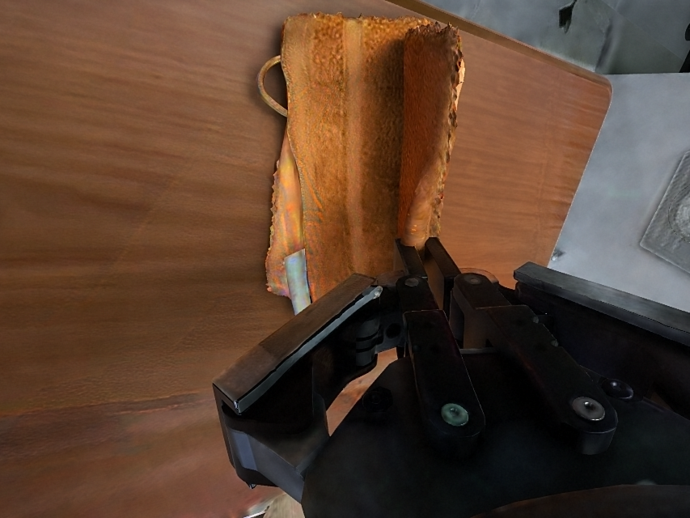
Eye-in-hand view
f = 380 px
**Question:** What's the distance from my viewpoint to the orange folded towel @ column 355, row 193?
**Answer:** Looks like 21.2 centimeters.

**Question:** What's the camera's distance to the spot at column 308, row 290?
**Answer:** The depth is 22.6 centimeters.

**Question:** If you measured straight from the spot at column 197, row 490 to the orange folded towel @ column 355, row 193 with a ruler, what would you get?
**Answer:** The distance is about 22.4 centimeters.

